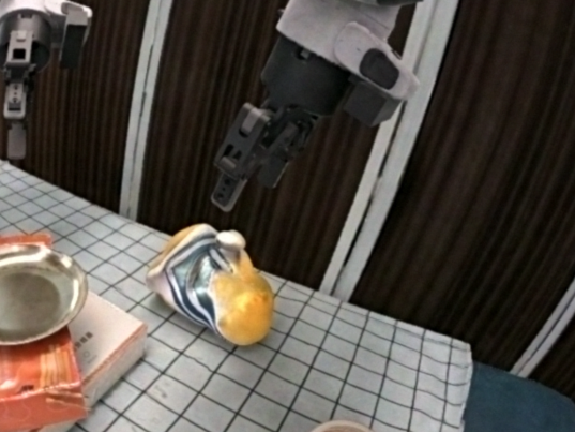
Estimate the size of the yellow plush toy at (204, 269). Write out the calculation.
Real size ≈ 15.6 cm
Opposite edges: (168, 242), (271, 320)
Size in pixels = √((271 - 168)² + (320 - 242)²) = 129 px
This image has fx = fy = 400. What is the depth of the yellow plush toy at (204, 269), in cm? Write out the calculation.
Depth = focal length × real size / size in pixels = 400 × 15.6 / 129 = 48.4 cm
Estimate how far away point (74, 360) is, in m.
0.283
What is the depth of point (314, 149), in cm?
59.7
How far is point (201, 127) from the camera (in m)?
0.715
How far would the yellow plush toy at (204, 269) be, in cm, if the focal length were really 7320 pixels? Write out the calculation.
Depth = focal length × real size / size in pixels = 7320 × 15.6 / 129 = 885.2 cm
